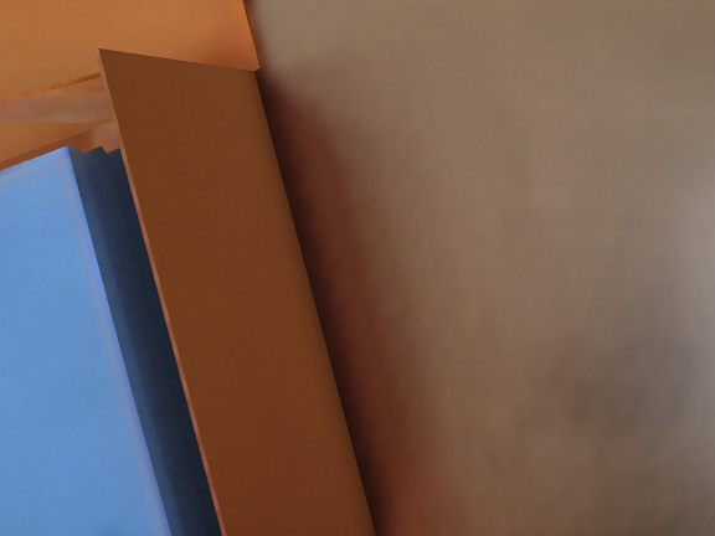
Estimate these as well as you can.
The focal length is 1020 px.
[request] From the camera, how far is the surface at column 596, row 357?
[reply] 20.9 cm.
[request] Tell me how far it is between the surface at column 402, row 65 and the surface at column 5, row 25.
[reply] Roughly 10.5 cm in a straight line.
[request] I'd like the distance from the camera to the surface at column 186, row 318.
[reply] 18.3 cm, roughly.
[request] For this image, is the surface at column 402, row 65 less than 8.9 cm away from the camera? True or false?
[reply] False.
[request] Based on this photo, what's the distance between the surface at column 500, row 320 and the surface at column 651, row 240?
[reply] Somewhere around 3.5 cm.
